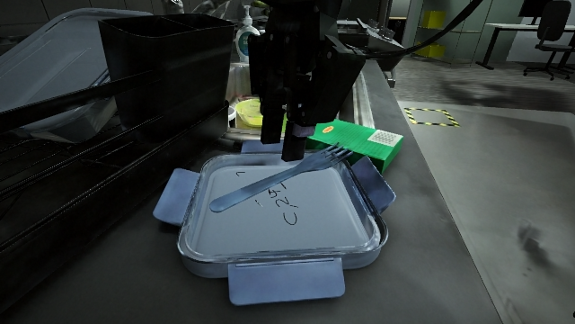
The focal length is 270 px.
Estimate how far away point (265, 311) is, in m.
0.180
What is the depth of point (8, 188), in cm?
15.9
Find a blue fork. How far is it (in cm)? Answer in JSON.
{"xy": [323, 164], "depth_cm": 30.7}
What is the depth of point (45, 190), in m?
0.270
